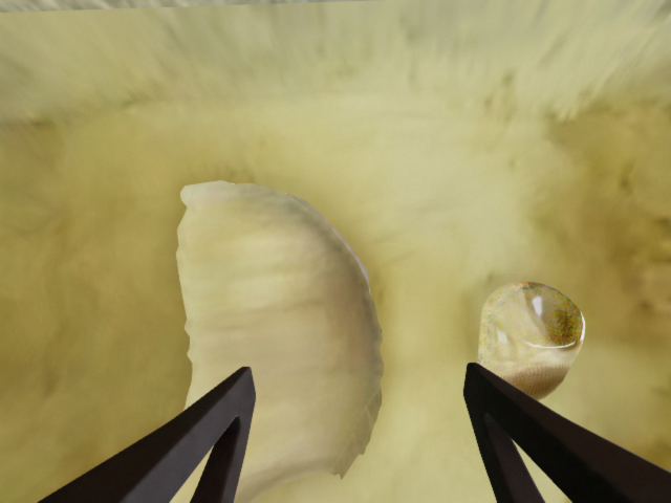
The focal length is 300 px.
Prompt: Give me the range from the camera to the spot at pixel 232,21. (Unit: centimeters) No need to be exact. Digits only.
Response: 11

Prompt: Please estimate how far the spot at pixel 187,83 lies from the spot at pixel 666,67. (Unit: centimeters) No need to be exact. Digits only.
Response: 23

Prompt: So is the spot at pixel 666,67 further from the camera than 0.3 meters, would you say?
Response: no

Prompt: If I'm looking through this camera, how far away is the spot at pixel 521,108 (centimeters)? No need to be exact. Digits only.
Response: 17

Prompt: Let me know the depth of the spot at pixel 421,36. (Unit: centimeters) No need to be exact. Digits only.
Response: 12

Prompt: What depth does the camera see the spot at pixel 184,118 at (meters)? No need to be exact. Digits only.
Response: 0.16

